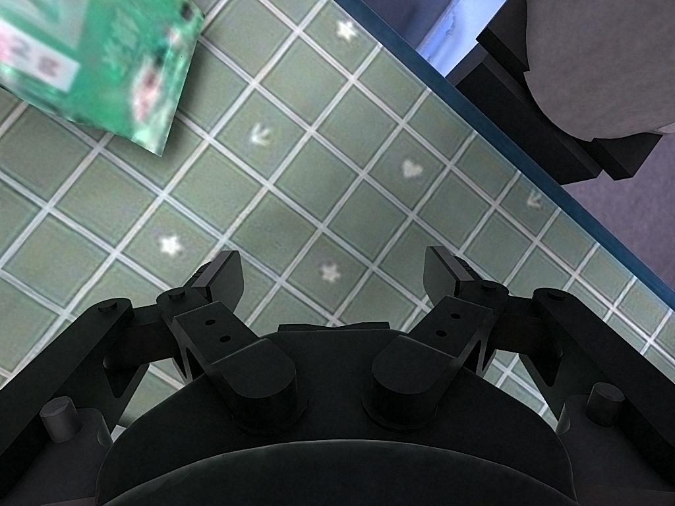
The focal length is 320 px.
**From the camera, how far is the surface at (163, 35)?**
7.1 inches.

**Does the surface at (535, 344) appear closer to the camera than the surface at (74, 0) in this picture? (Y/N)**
Y.

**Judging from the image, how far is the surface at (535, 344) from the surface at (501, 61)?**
9.7 inches.

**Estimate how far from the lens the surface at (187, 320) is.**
3.2 inches.

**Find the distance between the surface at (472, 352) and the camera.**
3.4 inches.

